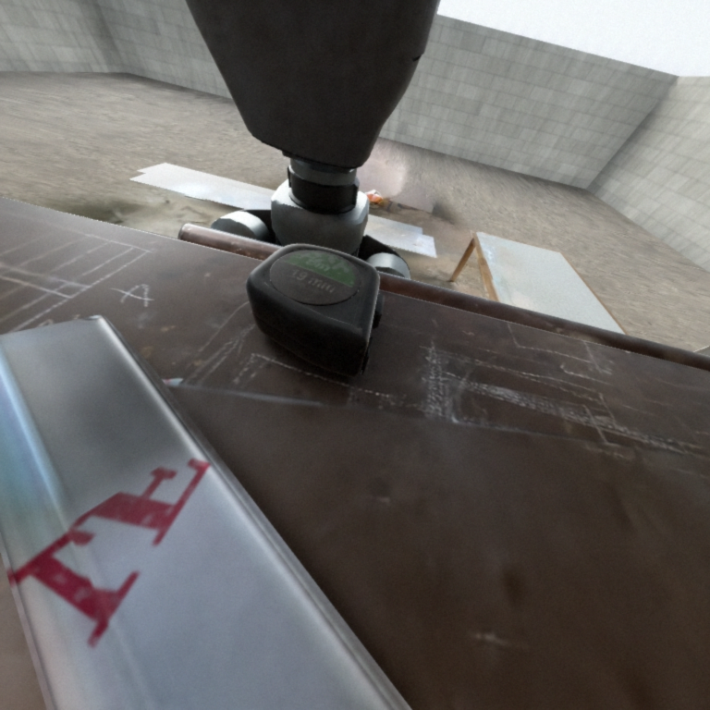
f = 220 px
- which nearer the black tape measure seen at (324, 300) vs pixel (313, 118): black tape measure seen at (324, 300)
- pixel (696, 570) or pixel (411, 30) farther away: pixel (411, 30)
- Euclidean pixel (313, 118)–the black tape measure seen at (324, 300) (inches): 7.9
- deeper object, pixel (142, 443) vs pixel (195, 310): pixel (195, 310)
